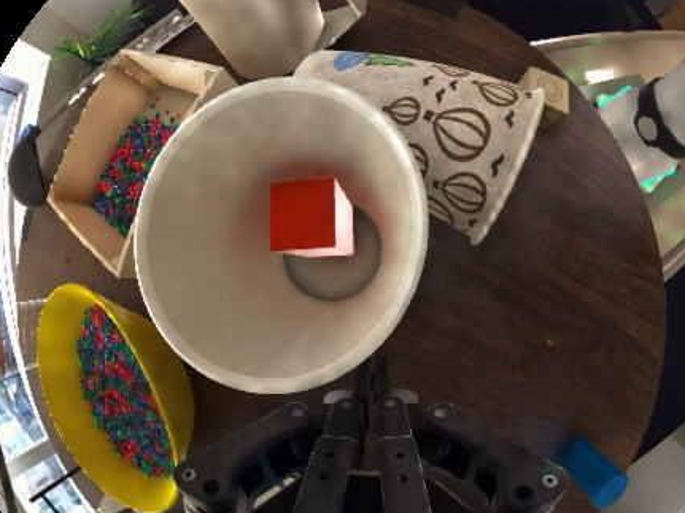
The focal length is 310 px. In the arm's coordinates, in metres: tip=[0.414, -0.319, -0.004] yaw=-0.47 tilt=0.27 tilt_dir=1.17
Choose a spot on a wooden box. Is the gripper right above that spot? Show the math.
Wooden box: pixel (80, 173)
Where the gripper would land: (376, 354)
Gap right in the image ~ -0.242 m
Gap up in the image ~ 0.138 m
Image right, in the arm's axes = (cos(yaw), sin(yaw)) = (cos(-0.47), sin(-0.47)) = (0.892, -0.453)
Image up, in the arm's axes = (-sin(yaw), cos(yaw)) = (0.453, 0.892)
Move = gap right * image right + gap up * image up = -0.242 * (0.892, -0.453) + 0.138 * (0.453, 0.892) = (-0.153, 0.233) m
Target = tip + move = (0.414, -0.319) + (-0.153, 0.233) = (0.261, -0.086) m
Length of the move = sqrt((-0.153)**2 + 0.233**2) = 0.279 m
Lined up (within 0.02 m)? 0.279 >= 0.02, so no
